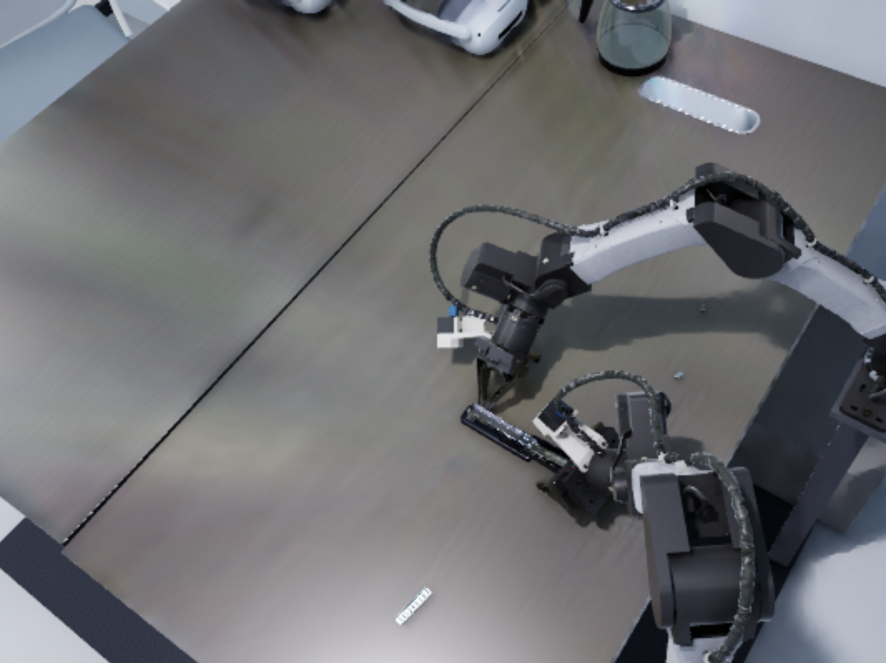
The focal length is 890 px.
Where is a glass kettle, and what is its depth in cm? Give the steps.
Location: (620, 30)
Opposite edges: (597, 38), (671, 38)
Size in pixels = 671 − 597 = 74 px
Physical size ≈ 13.2 cm
Distance from the camera = focal length × physical size / size in pixels = 890 × 13.2 / 74 = 158.8 cm
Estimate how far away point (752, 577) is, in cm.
66.8
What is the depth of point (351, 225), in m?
1.48
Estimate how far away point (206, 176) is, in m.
1.56
